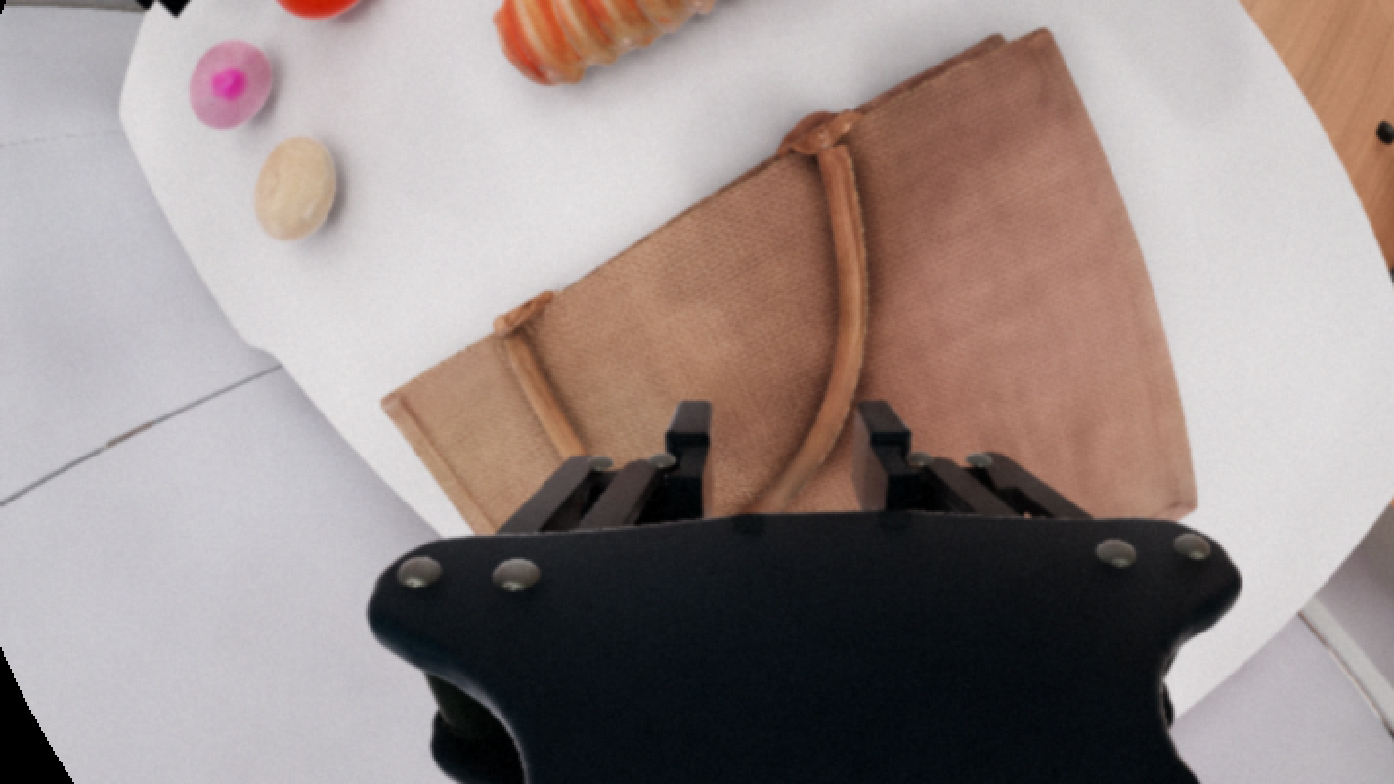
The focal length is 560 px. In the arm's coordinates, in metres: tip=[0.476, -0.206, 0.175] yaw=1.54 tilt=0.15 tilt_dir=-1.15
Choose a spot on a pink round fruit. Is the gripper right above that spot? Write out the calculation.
Pink round fruit: pixel (231, 71)
Going straight down, the gripper lands at: (808, 307)
Offset right in the picture ≈ -0.350 m
Offset up in the picture ≈ 0.154 m
Picture right, in the arm's axes = (cos(yaw), sin(yaw)) = (cos(1.54), sin(1.54)) = (0.031, 1.000)
Picture up, in the arm's axes = (-sin(yaw), cos(yaw)) = (-1.000, 0.031)
Move = offset right × picture right + offset up × picture up = -0.350 × (0.031, 1.000) + 0.154 × (-1.000, 0.031) = (-0.165, -0.345) m
New position = tip + move = (0.476, -0.206) + (-0.165, -0.345) = (0.311, -0.551) m
Distance to move = √((-0.165)² + (-0.345)²) = 0.382 m
Lined up (within 0.02 m)? 0.382 ≥ 0.02, so no
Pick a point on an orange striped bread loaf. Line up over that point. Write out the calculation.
Orange striped bread loaf: pixel (595, 12)
Going straight down, the gripper lands at: (808, 307)
Offset right in the picture ≈ -0.084 m
Offset up in the picture ≈ 0.126 m
Picture right, in the arm's axes = (cos(yaw), sin(yaw)) = (cos(1.54), sin(1.54)) = (0.031, 1.000)
Picture up, in the arm's axes = (-sin(yaw), cos(yaw)) = (-1.000, 0.031)
Move = offset right × picture right + offset up × picture up = -0.084 × (0.031, 1.000) + 0.126 × (-1.000, 0.031) = (-0.129, -0.080) m
New position = tip + move = (0.476, -0.206) + (-0.129, -0.080) = (0.347, -0.286) m
Distance to move = √((-0.129)² + (-0.080)²) = 0.152 m
Lined up before moving (within 0.02 m)? 0.152 ≥ 0.02, so no
